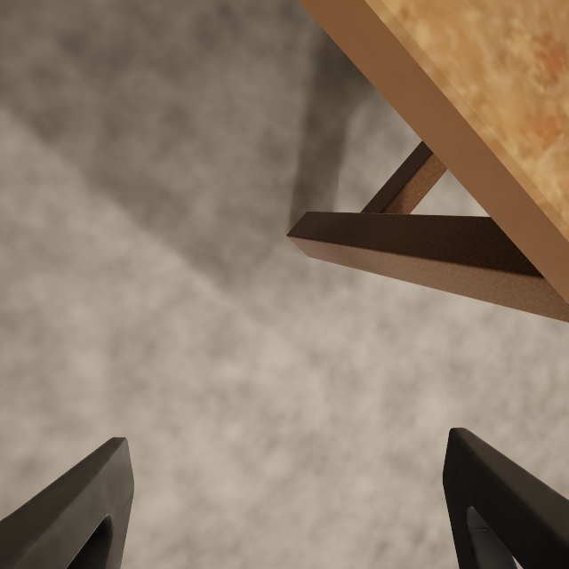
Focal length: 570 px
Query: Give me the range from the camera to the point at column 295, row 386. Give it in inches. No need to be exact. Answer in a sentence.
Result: The z-distance from the camera to the point at column 295, row 386 is 42 in.
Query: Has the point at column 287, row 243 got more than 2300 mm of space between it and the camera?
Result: no
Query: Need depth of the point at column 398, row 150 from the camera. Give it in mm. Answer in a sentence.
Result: The camera sees the point at column 398, row 150 at a depth of 1057 mm.
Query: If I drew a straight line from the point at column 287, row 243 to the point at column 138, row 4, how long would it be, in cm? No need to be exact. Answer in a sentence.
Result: distance from the point at column 287, row 243 to the point at column 138, row 4 is roughly 45 cm
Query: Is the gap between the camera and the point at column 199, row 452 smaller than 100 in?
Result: yes
